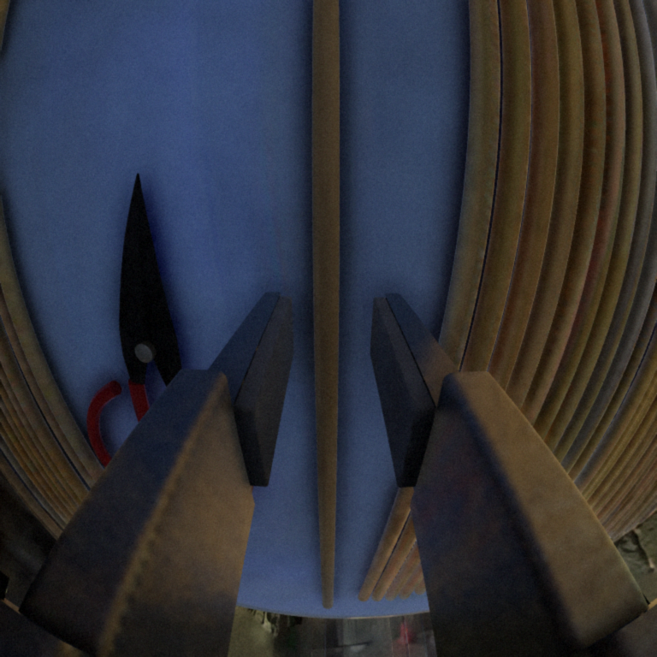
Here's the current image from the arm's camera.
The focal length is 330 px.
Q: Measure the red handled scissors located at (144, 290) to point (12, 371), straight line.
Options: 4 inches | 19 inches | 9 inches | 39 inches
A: 4 inches
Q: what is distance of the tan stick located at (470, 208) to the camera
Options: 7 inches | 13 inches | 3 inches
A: 3 inches
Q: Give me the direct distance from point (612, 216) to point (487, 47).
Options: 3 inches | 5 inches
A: 3 inches
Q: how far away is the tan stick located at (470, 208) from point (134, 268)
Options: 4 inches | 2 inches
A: 4 inches
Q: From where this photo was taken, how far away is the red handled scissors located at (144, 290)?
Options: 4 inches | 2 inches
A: 4 inches
